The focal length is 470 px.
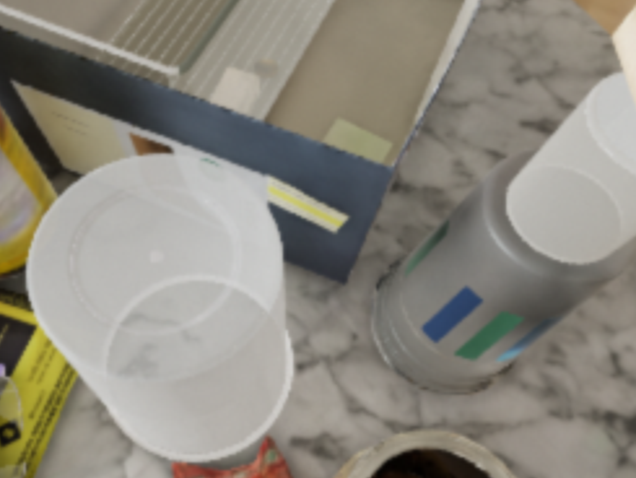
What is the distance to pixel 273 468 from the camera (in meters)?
0.242

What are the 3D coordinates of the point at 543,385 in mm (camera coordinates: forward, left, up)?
(295, -134, -92)

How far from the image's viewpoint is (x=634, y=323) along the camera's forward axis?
0.326 metres

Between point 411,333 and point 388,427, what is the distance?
58 mm

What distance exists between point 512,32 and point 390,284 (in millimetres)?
279

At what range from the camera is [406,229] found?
340 millimetres

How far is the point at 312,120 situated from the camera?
37.5cm

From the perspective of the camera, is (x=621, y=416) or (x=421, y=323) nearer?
(x=421, y=323)

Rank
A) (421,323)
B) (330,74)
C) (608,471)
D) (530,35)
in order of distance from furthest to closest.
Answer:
(530,35) → (330,74) → (608,471) → (421,323)

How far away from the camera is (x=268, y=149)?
22.7 centimetres

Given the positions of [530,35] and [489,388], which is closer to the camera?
[489,388]

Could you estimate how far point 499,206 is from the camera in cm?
20.3

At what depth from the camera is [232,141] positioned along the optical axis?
23.1cm

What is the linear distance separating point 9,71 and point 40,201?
0.069 meters

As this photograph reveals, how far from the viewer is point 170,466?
240mm

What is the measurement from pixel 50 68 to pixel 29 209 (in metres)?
0.077

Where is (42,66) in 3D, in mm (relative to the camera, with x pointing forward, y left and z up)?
(236, 139, 84)
